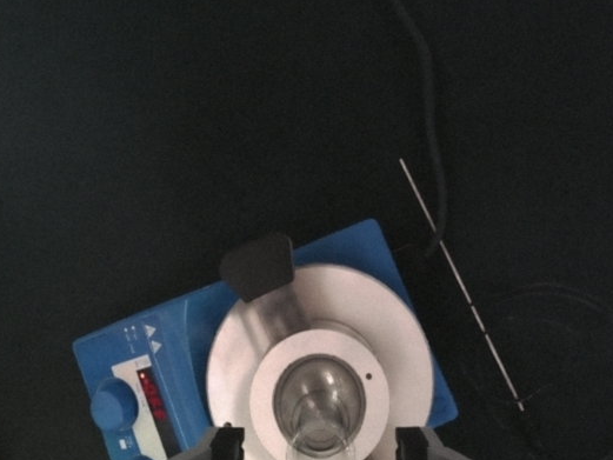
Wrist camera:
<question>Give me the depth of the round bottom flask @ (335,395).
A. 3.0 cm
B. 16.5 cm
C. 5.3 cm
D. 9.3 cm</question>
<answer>B</answer>
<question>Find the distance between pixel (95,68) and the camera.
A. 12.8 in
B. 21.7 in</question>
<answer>A</answer>
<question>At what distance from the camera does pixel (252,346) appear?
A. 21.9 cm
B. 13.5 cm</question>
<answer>A</answer>
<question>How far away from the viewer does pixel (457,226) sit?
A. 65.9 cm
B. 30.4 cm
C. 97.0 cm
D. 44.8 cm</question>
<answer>B</answer>
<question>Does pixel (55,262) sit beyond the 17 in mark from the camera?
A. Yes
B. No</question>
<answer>B</answer>
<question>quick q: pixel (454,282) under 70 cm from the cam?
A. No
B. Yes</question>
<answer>B</answer>
